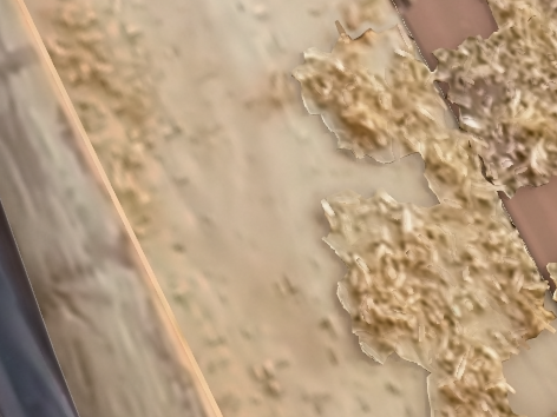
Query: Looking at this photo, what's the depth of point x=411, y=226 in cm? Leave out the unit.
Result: 113
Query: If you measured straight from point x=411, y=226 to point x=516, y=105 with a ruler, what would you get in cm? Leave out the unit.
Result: 6
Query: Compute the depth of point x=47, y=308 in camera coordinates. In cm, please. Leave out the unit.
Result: 107
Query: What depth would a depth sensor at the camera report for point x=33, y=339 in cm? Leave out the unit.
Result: 104
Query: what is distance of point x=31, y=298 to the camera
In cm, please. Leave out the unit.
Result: 105
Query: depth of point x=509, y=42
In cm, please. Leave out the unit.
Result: 116
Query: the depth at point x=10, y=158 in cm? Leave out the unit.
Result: 109
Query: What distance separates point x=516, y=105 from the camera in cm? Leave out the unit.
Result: 115
